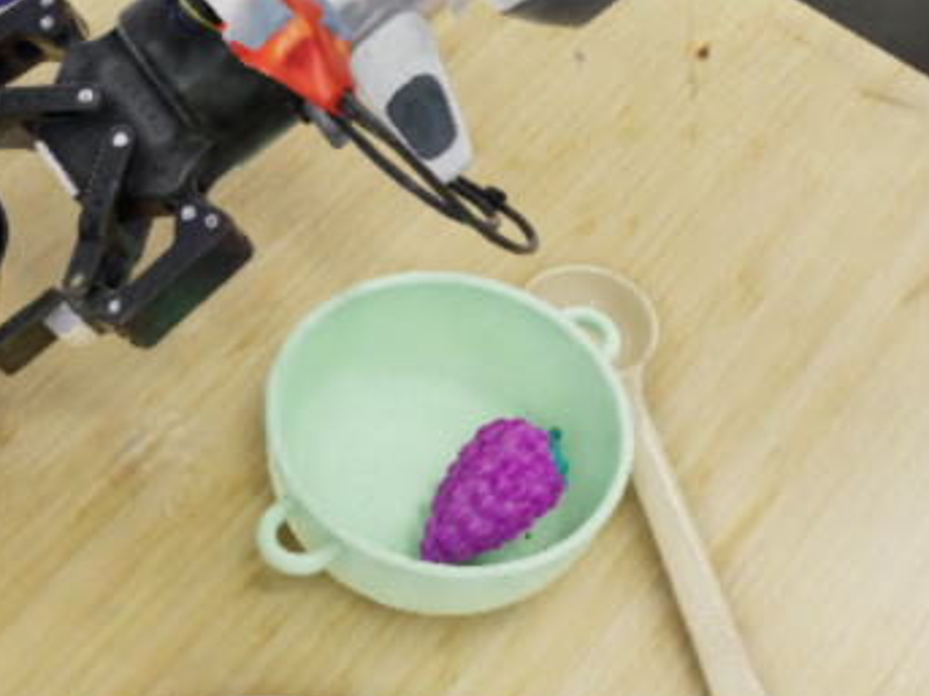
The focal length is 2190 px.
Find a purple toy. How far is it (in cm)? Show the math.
Pixel: (524, 469)
Edges: (452, 461), (530, 529)
Span in pixels = sqrt((530 - 452)^2 + (529 - 461)^2) = 103 px
Real span ≈ 4.4 cm
Distance = focal length * real span / span in pixels = 2190 * 4.4 / 103 = 93.6 cm
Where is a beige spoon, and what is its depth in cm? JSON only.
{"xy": [678, 542], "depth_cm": 94.1}
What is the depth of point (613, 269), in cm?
105.1
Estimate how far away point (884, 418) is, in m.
1.031
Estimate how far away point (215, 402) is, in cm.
95.8
